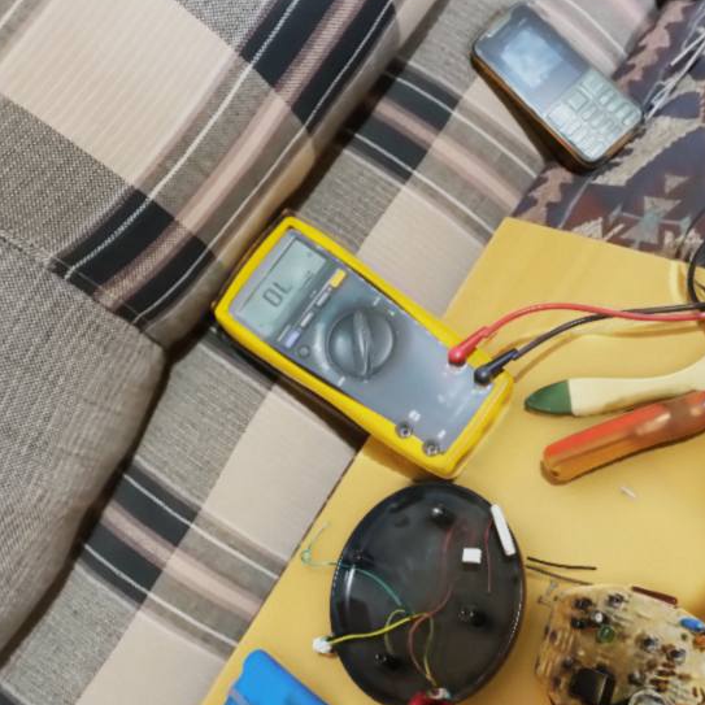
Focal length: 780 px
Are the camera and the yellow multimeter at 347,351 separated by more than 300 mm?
Yes
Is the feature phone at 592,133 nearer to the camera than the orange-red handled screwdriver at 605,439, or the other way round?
The orange-red handled screwdriver
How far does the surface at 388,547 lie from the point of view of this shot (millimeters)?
454 mm
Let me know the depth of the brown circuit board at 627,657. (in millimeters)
351 mm
